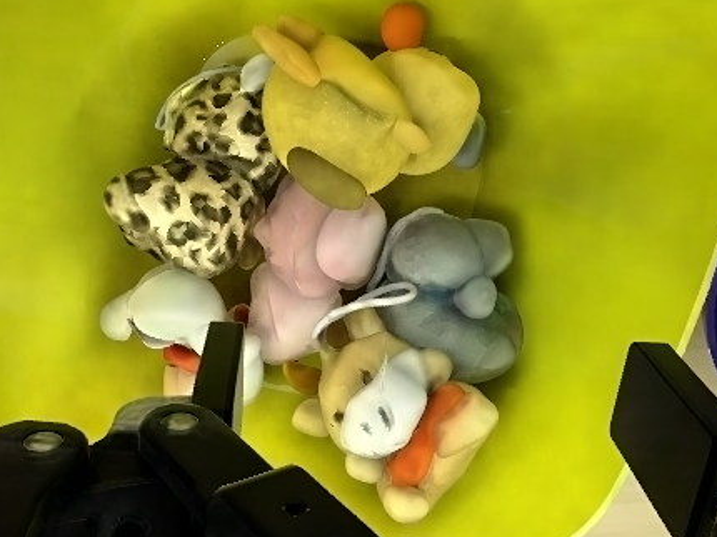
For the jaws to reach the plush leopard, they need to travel 2.0 in left, 0.3 in up and 3.6 in forward.
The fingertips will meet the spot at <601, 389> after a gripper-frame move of 2.7 in right, 1.9 in down and 3.0 in forward.
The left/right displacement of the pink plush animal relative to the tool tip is 1.0 in left.
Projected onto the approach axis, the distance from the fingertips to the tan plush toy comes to 2.6 in.
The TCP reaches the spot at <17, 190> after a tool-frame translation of 4.1 in left, 0.6 in up and 2.9 in forward.
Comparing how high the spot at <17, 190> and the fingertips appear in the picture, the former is higher.
